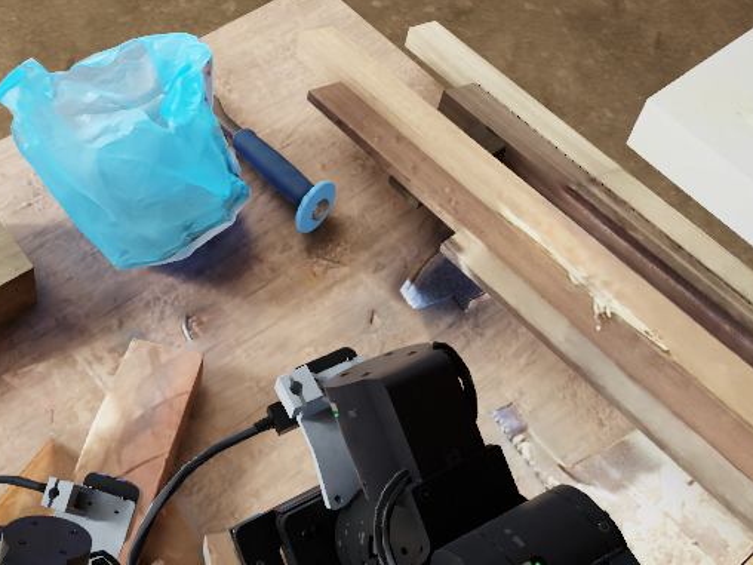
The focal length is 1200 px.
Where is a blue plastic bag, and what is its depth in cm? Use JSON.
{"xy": [143, 163], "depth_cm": 105.3}
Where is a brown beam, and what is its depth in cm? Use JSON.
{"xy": [734, 470], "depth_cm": 97.9}
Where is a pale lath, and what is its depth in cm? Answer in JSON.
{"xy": [439, 58], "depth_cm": 129.8}
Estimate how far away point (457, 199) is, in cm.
113.7
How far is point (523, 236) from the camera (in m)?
1.11
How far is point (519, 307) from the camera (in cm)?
106.8
